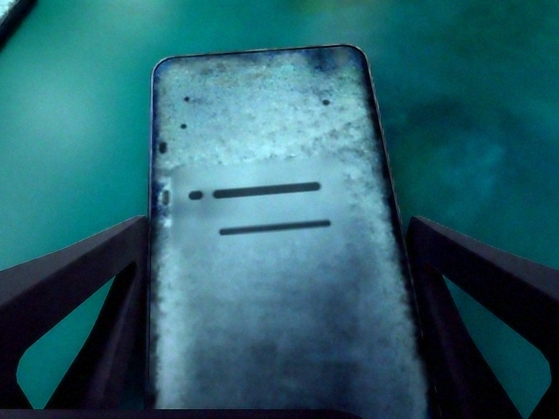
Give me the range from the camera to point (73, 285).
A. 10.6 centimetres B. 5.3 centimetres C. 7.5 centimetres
C

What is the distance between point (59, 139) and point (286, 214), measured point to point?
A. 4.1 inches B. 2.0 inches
A

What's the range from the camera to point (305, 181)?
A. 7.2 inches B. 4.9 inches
B

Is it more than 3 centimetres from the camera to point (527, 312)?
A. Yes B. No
A

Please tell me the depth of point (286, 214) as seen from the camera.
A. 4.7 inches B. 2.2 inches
A

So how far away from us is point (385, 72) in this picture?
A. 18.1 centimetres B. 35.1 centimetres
A

